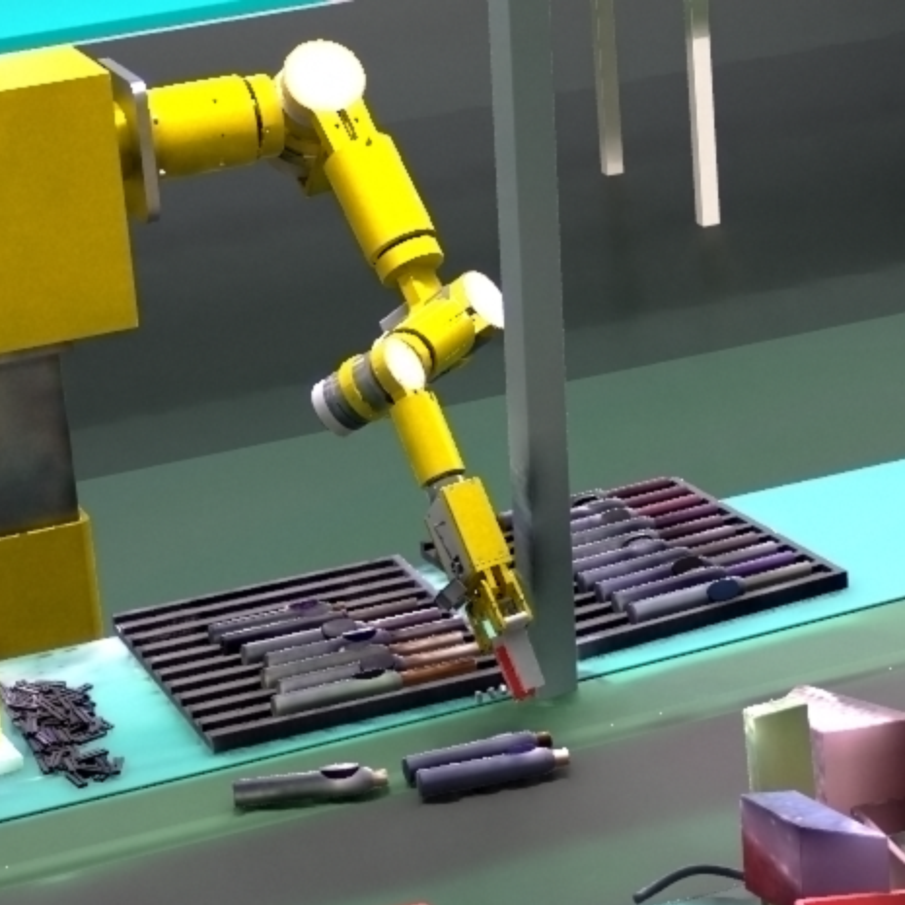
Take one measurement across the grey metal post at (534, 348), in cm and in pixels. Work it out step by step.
True span ≈ 5.9 cm
Endpoints: (504, 350), (564, 348)
Span in pixels = √((564 - 504)² + (350 - 348)²) = 60 px
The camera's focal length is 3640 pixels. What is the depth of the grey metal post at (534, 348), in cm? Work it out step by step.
Distance = focal length × true span / span in pixels = 3640 × 5.9 / 60 = 357.9 cm
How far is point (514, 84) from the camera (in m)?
3.48
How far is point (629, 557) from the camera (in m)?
3.97
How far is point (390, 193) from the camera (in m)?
4.01
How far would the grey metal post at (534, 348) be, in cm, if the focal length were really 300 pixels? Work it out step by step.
Distance = focal length × true span / span in pixels = 300 × 5.9 / 60 = 29.5 cm
